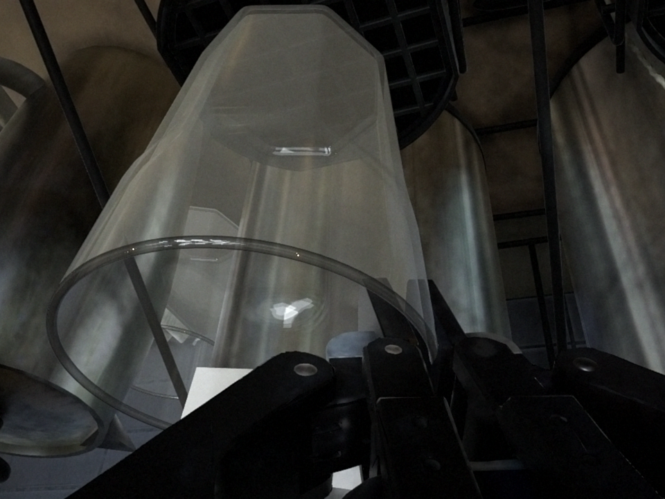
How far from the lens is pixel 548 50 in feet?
1.154

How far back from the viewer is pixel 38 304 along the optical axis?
0.809 ft

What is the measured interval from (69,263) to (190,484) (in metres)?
0.195

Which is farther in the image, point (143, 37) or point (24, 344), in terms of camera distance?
point (143, 37)

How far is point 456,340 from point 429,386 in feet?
0.087

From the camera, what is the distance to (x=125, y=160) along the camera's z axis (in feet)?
0.999

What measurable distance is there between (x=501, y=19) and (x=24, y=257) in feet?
0.835

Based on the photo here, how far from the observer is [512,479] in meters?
0.096

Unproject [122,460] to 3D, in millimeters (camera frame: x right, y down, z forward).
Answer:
(-31, 31, 92)

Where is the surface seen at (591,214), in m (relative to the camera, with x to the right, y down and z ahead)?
(0.114, -0.015, 0.281)

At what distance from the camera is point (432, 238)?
283mm

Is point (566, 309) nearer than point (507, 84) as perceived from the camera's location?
No

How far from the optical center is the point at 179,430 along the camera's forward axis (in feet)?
0.327

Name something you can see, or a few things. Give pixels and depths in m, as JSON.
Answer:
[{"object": "drip tray grid", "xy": [421, 107], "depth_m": 0.255}, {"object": "clear plastic container", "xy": [290, 168], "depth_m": 0.135}, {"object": "black rack", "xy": [548, 185], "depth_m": 0.245}]

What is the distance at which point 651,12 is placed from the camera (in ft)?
0.721

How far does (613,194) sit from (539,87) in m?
0.073

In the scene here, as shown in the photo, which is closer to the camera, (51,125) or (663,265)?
(663,265)

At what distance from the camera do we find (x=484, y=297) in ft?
0.922
